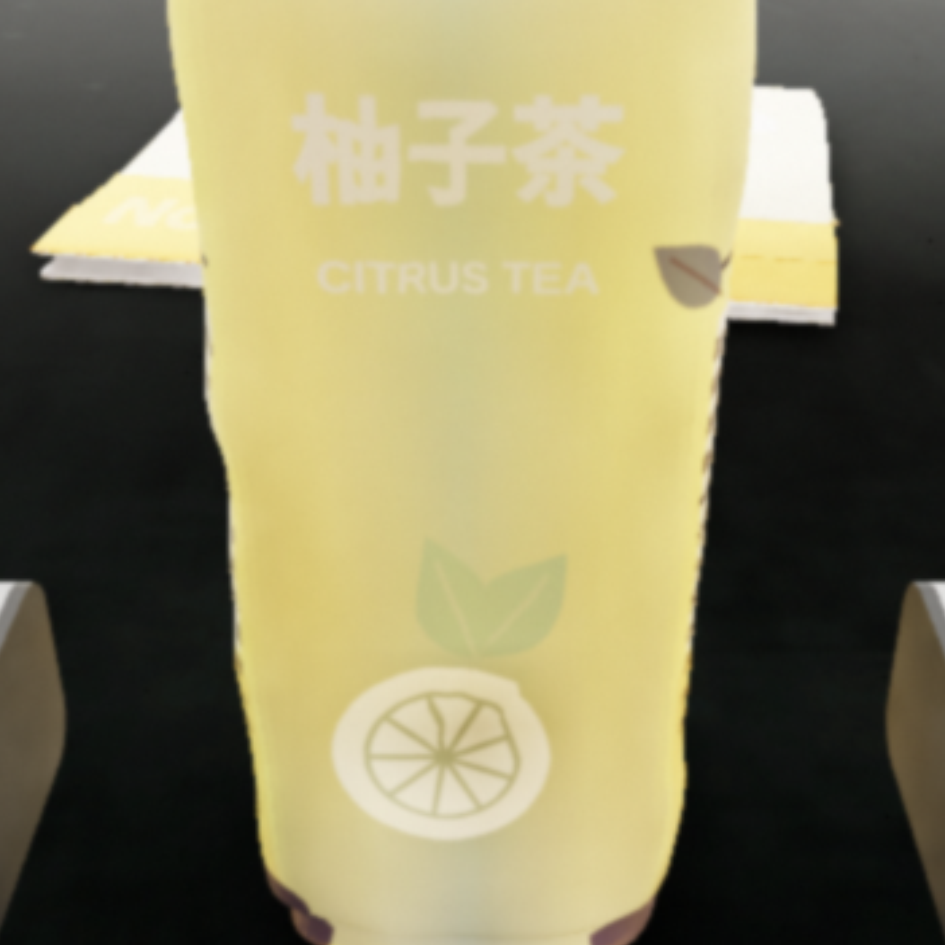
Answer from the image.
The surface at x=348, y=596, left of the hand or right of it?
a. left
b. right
a. left
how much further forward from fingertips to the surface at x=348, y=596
1.9 cm
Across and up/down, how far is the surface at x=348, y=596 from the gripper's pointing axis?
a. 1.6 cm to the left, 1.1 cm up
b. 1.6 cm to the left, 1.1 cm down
b. 1.6 cm to the left, 1.1 cm down
